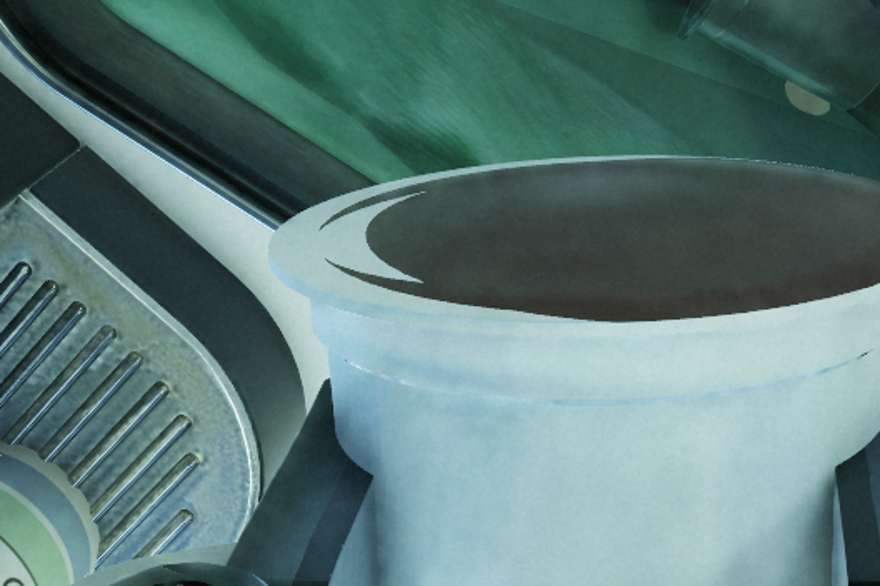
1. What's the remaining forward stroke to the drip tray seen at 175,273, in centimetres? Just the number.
39.7
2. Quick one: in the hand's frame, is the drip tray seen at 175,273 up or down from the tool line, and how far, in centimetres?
down: 11.3
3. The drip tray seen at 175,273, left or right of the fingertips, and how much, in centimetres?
left: 15.5
